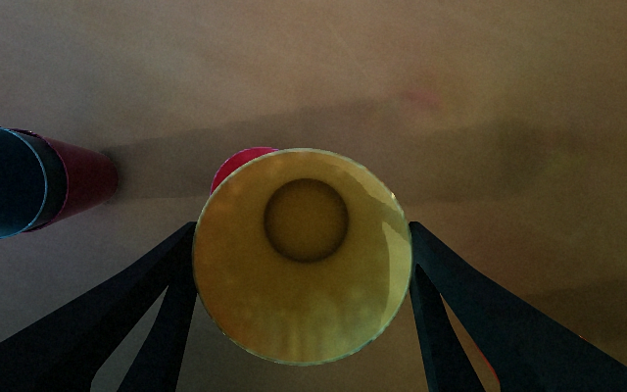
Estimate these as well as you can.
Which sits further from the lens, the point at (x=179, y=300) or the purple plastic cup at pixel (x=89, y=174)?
the purple plastic cup at pixel (x=89, y=174)
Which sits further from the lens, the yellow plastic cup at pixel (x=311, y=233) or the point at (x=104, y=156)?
the point at (x=104, y=156)
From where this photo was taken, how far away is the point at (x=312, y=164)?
0.132 meters
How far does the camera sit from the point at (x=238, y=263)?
0.146 meters
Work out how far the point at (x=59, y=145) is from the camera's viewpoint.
0.245 meters
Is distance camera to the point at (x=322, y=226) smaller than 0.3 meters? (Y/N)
Y
